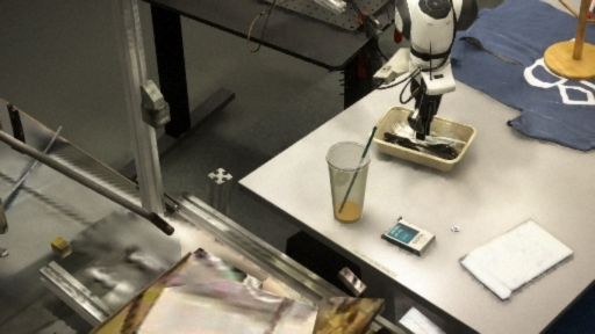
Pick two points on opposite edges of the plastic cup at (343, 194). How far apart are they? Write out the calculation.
Actual span ~ 7.0 cm
Edges: (331, 194), (364, 194)
Span in the image = 364 - 331 = 33 px
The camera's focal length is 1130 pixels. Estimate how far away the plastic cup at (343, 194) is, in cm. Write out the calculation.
Distance from the camera = focal length * actual span / span in the image = 1130 * 7.0 / 33 = 239.7 cm
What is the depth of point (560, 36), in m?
2.995
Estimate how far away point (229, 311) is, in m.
2.139
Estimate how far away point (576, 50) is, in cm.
286.9
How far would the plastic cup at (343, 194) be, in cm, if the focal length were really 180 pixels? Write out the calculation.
Distance from the camera = focal length * actual span / span in the image = 180 * 7.0 / 33 = 38.2 cm
